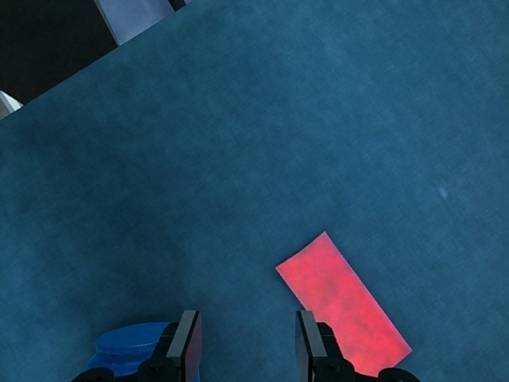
measured fingertip distance to point (27, 216) (millimeters)	195
left-right and up-down from the gripper's centerline to point (59, 184) (millimeters)	136 left, then 46 up
hand lateral shift for point (429, 327) (millimeters)	135 right
point (429, 327) depth value (millimeters)	302
point (59, 184) depth value (millimeters)	283
